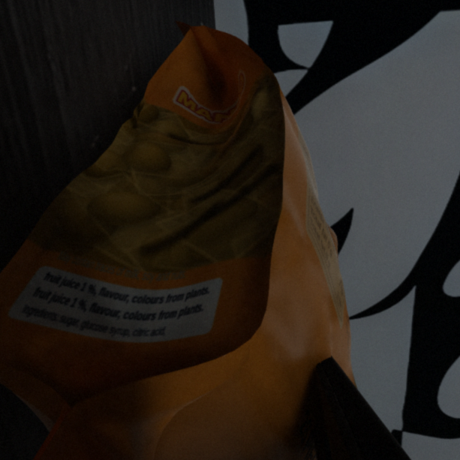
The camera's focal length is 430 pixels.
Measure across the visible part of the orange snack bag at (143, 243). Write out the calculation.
Real span ≈ 6.8 cm
Edge pixels: (23, 243), (337, 243)
Span in the image = 337 − 23 = 314 px
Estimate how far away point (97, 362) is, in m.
0.07
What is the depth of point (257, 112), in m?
0.12
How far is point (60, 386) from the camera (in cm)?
7.0
